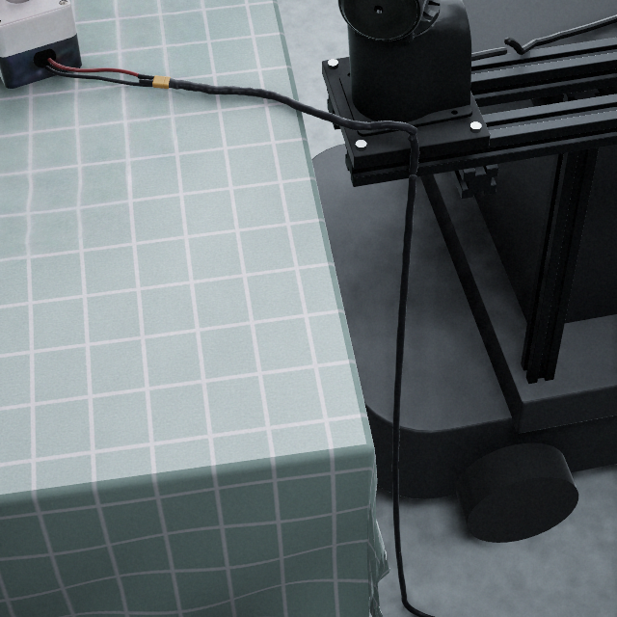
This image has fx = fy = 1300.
true distance the cart wires located at (527,47) to the surface at (155,136): 0.34 meters
farther from camera (the cart wires located at (527,47) vs the surface at (441,339)): the surface at (441,339)
camera depth of the surface at (465,211): 1.65 meters
